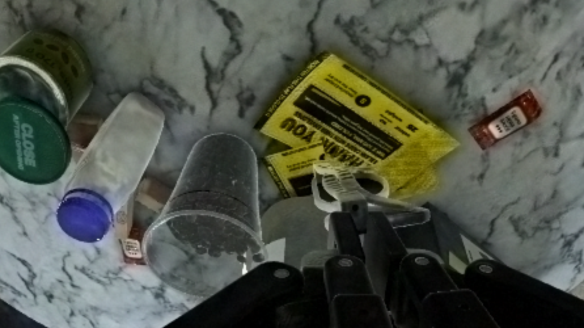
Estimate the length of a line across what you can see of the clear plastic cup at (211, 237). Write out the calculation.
True size ≈ 13.6 cm
Edges: (180, 293), (256, 157)
Size in the image = √((256 − 180)² + (293 − 157)²) = 156 px
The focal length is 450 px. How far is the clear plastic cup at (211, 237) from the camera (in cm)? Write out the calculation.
Distance from the camera = focal length × true size ÷ size in the image = 450 × 13.6 ÷ 156 = 39.2 cm
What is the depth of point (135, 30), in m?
0.339
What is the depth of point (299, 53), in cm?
35.5
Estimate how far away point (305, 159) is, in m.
0.416
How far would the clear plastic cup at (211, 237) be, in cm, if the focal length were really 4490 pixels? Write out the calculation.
Distance from the camera = focal length × true size ÷ size in the image = 4490 × 13.6 ÷ 156 = 391.4 cm
